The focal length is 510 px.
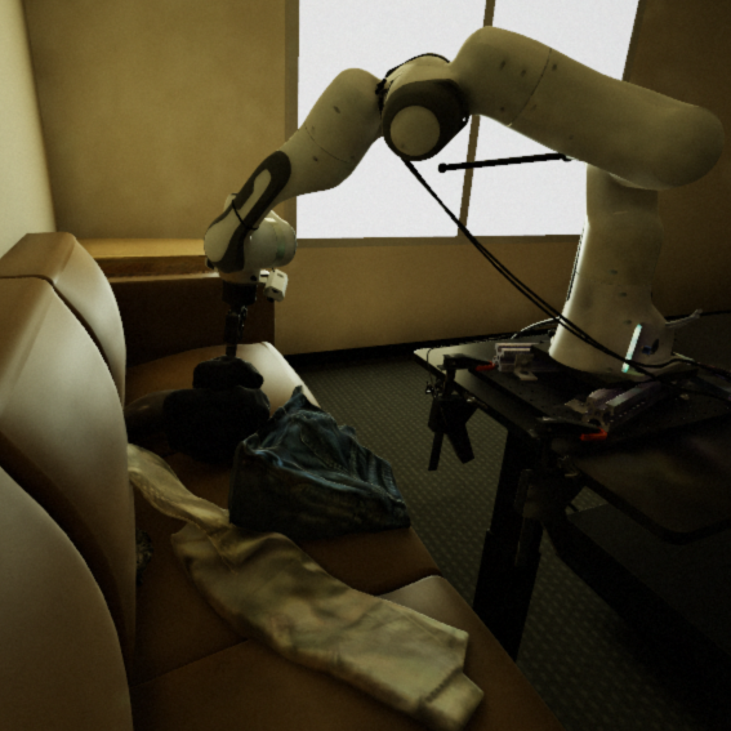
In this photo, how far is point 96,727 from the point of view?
42.5cm

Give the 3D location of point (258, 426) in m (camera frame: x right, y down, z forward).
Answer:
(-0.235, 0.132, 1.115)

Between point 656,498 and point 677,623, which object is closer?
point 656,498

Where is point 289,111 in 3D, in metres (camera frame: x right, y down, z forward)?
(-0.330, -1.096, 2.167)

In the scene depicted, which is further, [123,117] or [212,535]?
[123,117]

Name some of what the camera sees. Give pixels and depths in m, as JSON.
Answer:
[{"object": "blue denim jeans", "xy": [293, 489], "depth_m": 0.856}, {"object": "cream cloth", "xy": [230, 560], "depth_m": 0.821}]

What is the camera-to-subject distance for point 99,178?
6.632 ft

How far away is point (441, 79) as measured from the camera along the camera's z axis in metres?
0.680

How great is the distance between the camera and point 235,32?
6.641 feet

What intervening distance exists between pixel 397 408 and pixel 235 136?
139.4cm

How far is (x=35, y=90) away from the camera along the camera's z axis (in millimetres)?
1775

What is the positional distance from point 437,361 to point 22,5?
1913 mm

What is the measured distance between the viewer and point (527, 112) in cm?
69.5

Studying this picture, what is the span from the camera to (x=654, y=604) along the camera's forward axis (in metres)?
1.184

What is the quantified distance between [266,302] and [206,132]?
2.857 ft

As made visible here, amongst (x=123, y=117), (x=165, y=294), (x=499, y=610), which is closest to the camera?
(x=499, y=610)

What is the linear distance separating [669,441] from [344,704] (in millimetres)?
577

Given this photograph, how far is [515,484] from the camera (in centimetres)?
92.7
